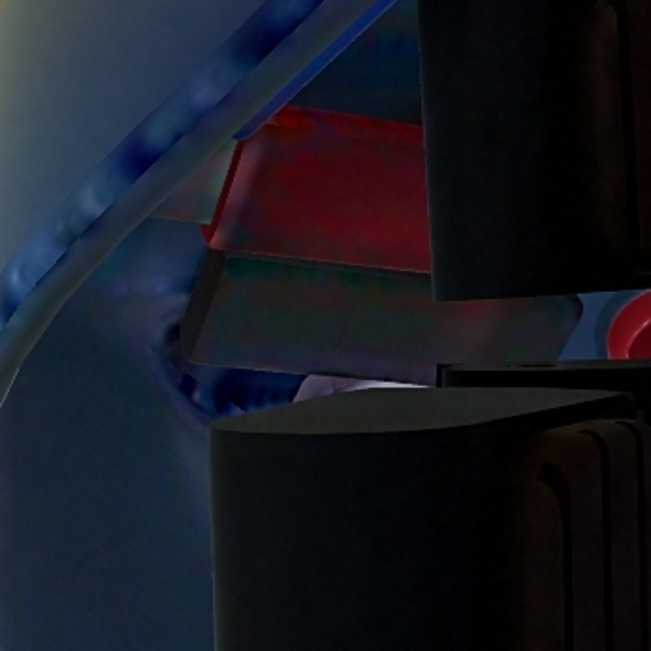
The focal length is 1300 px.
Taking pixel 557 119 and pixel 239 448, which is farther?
pixel 557 119

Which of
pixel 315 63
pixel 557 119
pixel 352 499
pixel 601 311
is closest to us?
pixel 352 499

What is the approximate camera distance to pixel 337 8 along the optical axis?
0.079m

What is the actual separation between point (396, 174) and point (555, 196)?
0.261 feet

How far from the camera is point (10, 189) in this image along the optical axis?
0.101 meters

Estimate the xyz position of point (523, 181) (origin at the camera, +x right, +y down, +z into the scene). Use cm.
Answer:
(1.2, -0.9, 7.8)

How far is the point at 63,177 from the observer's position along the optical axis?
9.2 centimetres

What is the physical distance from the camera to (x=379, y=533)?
46 mm

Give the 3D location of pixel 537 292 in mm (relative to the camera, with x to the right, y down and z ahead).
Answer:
(13, -2, 78)

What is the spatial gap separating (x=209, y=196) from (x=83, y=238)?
0.230ft

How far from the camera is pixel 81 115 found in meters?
0.096

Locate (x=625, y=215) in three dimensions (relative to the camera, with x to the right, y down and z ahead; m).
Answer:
(0.018, -0.006, 0.078)

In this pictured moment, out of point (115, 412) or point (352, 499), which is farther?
point (115, 412)

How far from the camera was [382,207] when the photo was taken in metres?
0.160

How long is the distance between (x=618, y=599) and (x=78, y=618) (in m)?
0.088

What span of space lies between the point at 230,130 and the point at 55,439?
70mm

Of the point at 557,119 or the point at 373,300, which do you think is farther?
the point at 373,300

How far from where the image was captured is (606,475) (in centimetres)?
5.4

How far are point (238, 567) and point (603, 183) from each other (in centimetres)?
3.9

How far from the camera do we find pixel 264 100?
0.082 m

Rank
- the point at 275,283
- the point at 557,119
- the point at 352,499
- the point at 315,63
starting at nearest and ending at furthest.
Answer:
the point at 352,499 < the point at 557,119 < the point at 315,63 < the point at 275,283

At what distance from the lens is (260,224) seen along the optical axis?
6.14 inches
